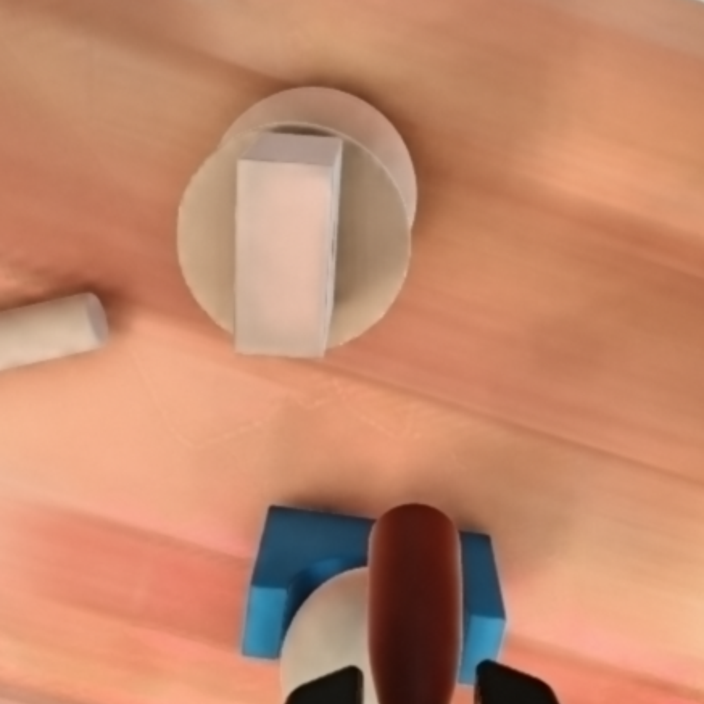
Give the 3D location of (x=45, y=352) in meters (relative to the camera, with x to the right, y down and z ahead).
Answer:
(-0.070, 0.000, 0.208)

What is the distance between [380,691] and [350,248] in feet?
0.233

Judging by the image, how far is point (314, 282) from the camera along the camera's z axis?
129 mm

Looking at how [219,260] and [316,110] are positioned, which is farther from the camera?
[316,110]

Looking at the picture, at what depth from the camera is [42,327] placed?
20.5cm

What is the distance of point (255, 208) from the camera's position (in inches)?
4.94

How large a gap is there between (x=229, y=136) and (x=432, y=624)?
0.343 ft

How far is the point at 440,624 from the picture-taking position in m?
0.136

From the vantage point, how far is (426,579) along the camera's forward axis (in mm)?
145

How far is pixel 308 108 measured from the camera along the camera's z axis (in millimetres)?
177

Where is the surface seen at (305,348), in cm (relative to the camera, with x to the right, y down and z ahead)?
(-0.7, -0.1, 13.3)

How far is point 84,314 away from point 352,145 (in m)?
0.087

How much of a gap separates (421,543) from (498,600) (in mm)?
64

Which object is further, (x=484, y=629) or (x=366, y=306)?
(x=484, y=629)

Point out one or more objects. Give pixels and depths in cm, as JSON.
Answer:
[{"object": "white block", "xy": [273, 308], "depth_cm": 13.0}]

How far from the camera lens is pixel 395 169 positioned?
180 millimetres

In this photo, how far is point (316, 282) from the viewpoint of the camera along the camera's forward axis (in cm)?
12.9

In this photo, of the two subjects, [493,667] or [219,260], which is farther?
[219,260]
